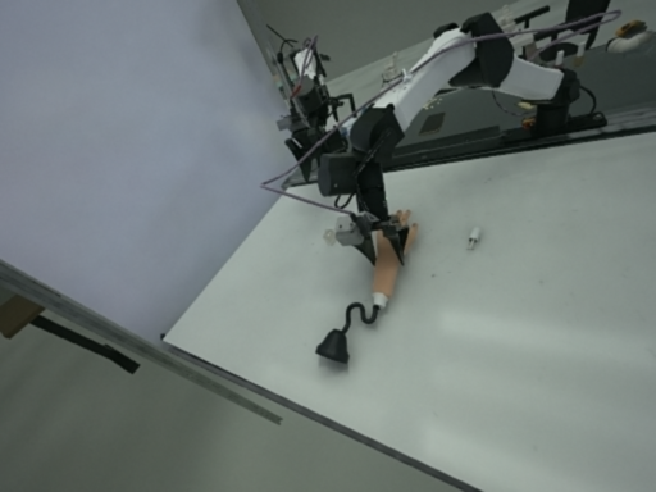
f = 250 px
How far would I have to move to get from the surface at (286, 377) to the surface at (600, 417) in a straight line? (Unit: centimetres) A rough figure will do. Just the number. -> 43
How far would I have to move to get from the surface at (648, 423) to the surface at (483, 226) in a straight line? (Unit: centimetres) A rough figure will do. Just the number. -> 35
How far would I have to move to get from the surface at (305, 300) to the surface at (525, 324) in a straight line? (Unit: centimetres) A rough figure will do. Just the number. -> 40
